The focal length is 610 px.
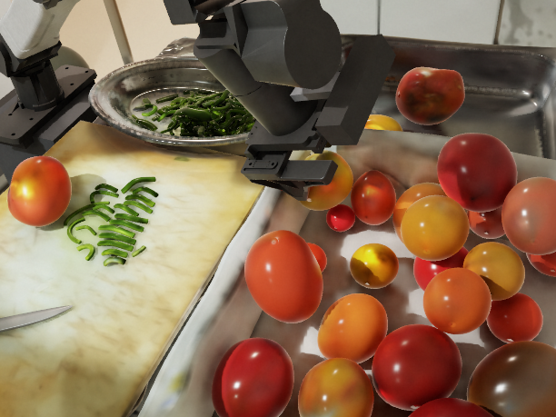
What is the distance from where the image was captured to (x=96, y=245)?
27.85 inches

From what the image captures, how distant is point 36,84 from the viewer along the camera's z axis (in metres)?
0.902

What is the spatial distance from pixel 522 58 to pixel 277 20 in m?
0.569

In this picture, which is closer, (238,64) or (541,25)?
(238,64)

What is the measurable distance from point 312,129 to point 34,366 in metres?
0.354

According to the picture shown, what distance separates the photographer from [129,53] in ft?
6.690

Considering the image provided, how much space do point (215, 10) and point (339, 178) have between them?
245 mm

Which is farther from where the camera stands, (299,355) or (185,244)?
(185,244)

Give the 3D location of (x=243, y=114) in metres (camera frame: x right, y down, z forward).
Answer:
(-0.050, -0.133, 0.863)

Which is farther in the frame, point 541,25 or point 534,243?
point 541,25

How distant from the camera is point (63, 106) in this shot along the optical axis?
0.950m

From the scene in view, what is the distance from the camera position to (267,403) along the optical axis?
48.9 centimetres

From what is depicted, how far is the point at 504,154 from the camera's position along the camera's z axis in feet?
1.888

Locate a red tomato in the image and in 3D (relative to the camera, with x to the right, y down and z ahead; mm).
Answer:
(262, 365), at (-13, 129, 498)

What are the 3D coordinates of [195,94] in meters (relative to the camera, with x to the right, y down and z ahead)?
(-0.125, -0.173, 0.924)

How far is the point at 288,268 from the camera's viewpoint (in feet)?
1.686

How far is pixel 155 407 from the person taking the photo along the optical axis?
1.492 ft

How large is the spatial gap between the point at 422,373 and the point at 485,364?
60 millimetres
